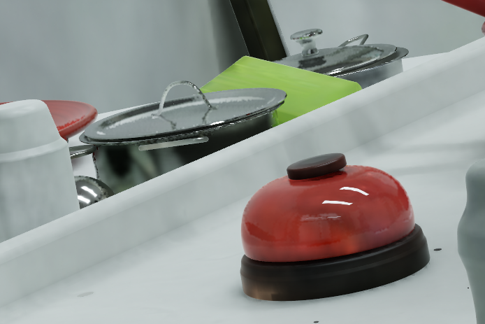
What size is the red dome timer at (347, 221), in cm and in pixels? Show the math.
Actual size ≈ 6.5 cm
Opposite edges: (241, 243), (412, 208)
Size in the image = √((412 - 241)² + (243 - 208)²) = 175 px
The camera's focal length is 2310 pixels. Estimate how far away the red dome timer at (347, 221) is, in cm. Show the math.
Distance = focal length · actual size / size in the image = 2310 · 6.5 / 175 = 85.8 cm
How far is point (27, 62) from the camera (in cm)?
202.0
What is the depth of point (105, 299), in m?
0.91
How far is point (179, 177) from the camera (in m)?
1.00
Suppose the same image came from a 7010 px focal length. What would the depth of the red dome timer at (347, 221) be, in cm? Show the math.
Distance = focal length · actual size / size in the image = 7010 · 6.5 / 175 = 260.4 cm
